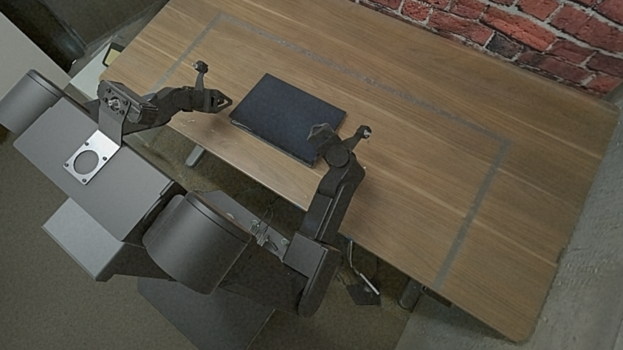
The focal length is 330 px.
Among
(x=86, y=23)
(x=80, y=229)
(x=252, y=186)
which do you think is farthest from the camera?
(x=86, y=23)

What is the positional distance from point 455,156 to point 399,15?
1.732ft

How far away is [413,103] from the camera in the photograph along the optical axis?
3.533 ft

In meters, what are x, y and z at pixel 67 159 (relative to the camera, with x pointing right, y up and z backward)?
(-0.374, 0.024, -0.455)

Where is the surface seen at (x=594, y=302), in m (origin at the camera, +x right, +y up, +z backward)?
(0.574, -0.265, -0.781)

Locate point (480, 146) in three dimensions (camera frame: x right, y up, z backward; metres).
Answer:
(0.473, 0.083, -1.034)

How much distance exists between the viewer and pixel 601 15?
3.013ft

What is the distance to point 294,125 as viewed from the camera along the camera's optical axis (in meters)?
1.00

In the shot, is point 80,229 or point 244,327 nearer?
point 80,229

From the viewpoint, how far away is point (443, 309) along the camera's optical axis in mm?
1399

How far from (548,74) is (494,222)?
0.51 metres

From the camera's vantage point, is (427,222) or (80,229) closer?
(80,229)

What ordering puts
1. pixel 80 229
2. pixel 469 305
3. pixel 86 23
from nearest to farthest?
pixel 80 229 → pixel 469 305 → pixel 86 23

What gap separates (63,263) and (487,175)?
6.755 ft

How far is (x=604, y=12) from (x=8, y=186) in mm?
2783

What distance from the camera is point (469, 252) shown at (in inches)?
36.61

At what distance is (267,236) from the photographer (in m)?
1.43

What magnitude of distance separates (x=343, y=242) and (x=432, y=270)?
896 millimetres

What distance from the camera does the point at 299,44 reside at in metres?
1.15

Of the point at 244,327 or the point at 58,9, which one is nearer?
the point at 244,327

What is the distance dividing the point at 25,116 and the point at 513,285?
1120 mm

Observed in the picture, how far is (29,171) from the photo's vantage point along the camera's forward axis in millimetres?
1849

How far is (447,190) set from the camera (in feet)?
3.23
